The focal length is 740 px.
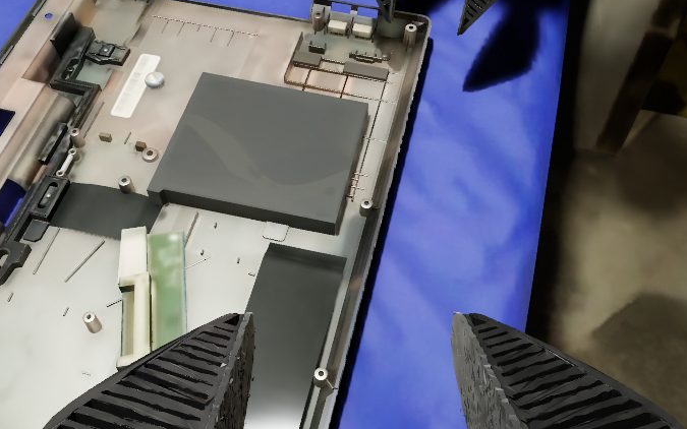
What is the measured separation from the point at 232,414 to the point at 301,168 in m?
0.27

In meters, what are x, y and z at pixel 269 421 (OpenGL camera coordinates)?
(-0.033, -0.091, -0.320)

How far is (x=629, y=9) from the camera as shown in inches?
43.80

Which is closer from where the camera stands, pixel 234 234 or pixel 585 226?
pixel 234 234

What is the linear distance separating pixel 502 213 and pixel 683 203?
3.428 ft

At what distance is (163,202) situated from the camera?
1.274ft

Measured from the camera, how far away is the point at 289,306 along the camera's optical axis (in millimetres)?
354

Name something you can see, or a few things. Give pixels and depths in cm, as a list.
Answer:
- dark grey flat drive (228, 147): 39.7 cm

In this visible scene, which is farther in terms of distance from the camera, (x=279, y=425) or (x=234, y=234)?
(x=234, y=234)

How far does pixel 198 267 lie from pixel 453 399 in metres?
0.14

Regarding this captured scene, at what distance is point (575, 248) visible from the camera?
1253 millimetres

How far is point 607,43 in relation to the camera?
117.2 centimetres

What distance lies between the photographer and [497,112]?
44.1 cm

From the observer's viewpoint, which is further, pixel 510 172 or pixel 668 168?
pixel 668 168

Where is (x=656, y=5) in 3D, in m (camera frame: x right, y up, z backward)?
(0.461, 0.308, -1.095)

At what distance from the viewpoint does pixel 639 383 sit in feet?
3.68

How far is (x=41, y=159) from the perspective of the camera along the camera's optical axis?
15.57 inches

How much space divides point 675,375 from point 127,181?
39.51 inches
